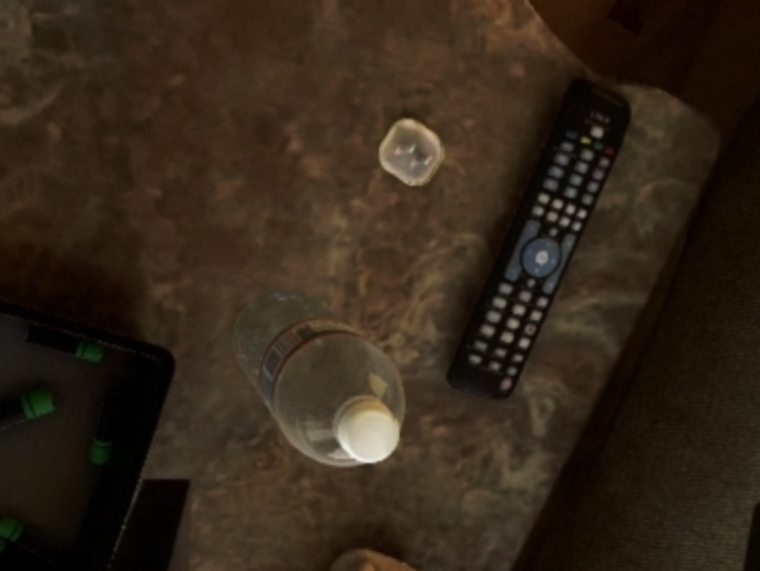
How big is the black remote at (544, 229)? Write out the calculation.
Real size ≈ 21.1 cm
Endpoints: (474, 395), (607, 85)
Size in pixels = √((607 − 474)² + (395 − 85)²) = 337 px
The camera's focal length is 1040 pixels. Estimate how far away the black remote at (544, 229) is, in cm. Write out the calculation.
Depth = focal length × real size / size in pixels = 1040 × 21.1 / 337 = 65.1 cm
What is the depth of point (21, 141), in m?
0.58
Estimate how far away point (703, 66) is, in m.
1.08
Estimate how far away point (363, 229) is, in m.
0.65
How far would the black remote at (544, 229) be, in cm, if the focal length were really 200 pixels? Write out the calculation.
Depth = focal length × real size / size in pixels = 200 × 21.1 / 337 = 12.5 cm
